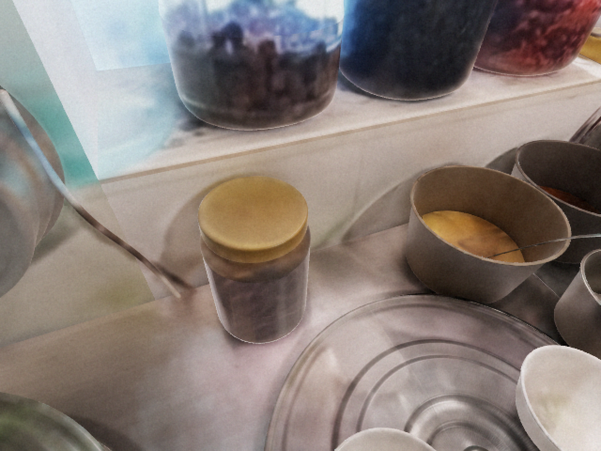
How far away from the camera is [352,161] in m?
0.447

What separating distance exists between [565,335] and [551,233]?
0.427 ft

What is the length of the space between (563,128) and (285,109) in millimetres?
510

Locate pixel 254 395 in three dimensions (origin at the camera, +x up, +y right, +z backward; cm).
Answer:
(-19.1, -5.1, -39.4)

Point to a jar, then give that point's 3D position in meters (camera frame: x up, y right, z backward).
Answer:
[273,262], at (-0.036, -0.026, -0.337)

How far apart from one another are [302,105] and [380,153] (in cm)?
13.1

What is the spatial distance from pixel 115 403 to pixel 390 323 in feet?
1.065

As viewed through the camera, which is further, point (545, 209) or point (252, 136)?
point (545, 209)

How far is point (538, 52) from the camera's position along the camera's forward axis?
0.497 meters

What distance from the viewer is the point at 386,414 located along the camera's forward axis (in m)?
0.350

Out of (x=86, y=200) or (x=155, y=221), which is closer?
(x=86, y=200)

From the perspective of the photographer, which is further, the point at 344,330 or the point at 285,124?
the point at 344,330

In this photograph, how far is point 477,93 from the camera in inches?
19.31

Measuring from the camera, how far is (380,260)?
53.7cm

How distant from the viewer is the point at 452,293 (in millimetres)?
471

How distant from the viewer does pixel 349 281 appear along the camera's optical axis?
0.508 metres

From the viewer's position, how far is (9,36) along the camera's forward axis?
0.785 feet

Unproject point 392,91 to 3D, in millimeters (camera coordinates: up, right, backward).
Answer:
(171, 118, -447)
